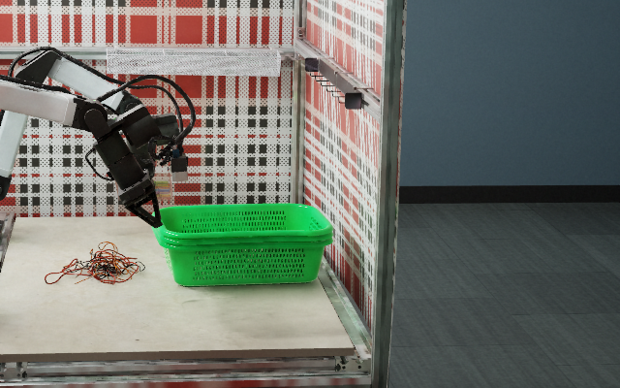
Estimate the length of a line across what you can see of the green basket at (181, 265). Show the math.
True span ≈ 33.5 cm
Opposite edges: (164, 256), (320, 266)
Span in pixels = √((320 - 164)² + (266 - 256)²) = 156 px
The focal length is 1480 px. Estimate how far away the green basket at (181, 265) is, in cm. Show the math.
Depth = focal length × true span / span in pixels = 1480 × 33.5 / 156 = 317.8 cm
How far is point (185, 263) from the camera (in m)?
3.131
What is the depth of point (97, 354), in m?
2.725
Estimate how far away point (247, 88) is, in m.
3.845
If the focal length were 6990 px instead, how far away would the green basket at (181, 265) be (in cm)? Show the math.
Depth = focal length × true span / span in pixels = 6990 × 33.5 / 156 = 1501.1 cm
